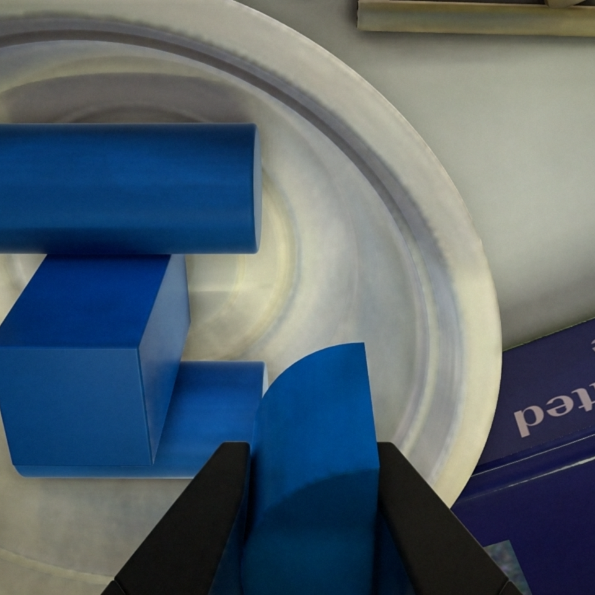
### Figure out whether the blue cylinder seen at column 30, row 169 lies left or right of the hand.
left

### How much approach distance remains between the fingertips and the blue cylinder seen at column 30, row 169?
6.7 centimeters

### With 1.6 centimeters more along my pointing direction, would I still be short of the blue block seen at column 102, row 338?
yes

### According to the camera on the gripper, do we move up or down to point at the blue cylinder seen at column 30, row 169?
up

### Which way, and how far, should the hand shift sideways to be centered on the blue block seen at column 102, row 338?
left by 3.7 centimeters

